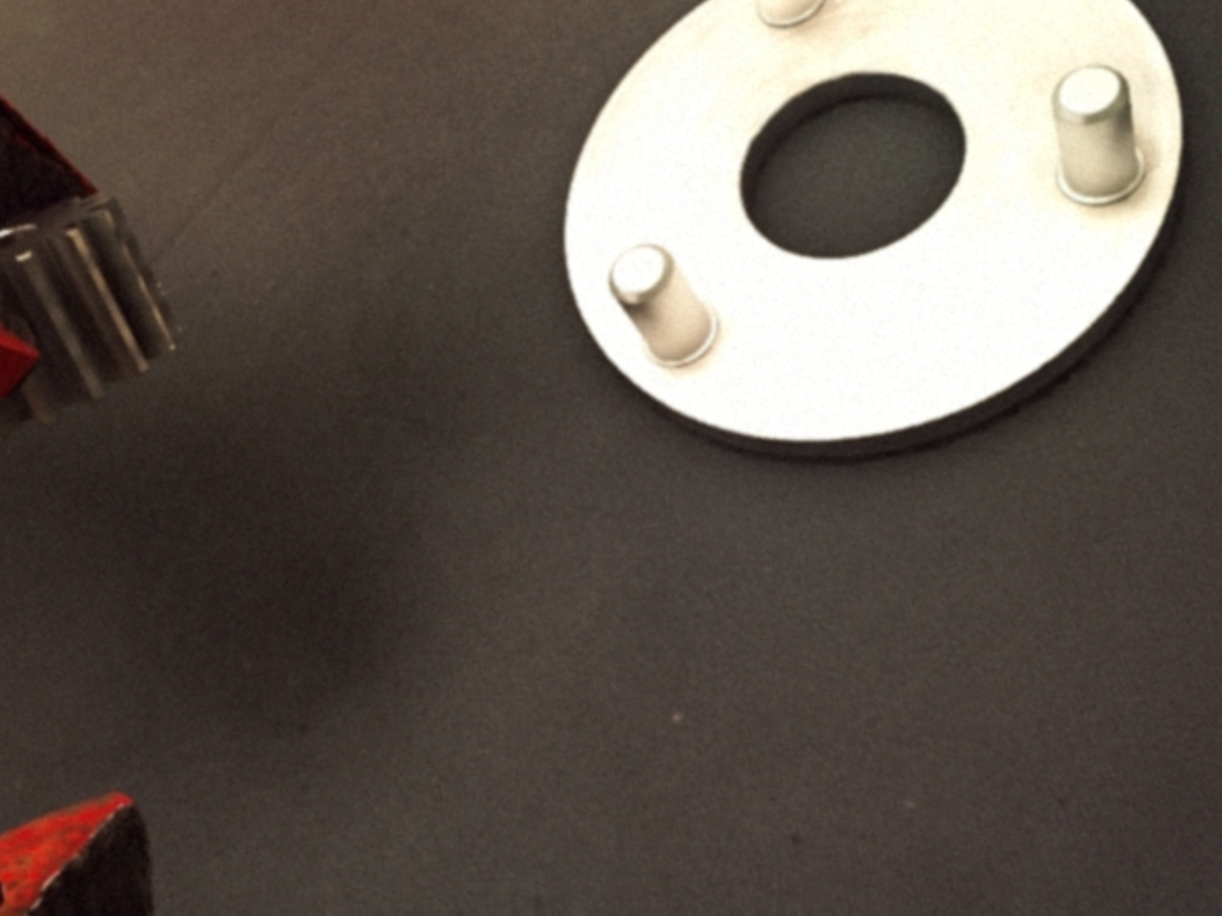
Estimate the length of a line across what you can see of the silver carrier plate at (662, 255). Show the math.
True size ≈ 13.6 cm
Edges: (568, 193), (1178, 193)
Size in the image = 1178 - 568 = 610 px
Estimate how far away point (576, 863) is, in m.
0.262
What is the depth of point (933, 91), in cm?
30.8
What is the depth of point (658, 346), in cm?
29.2
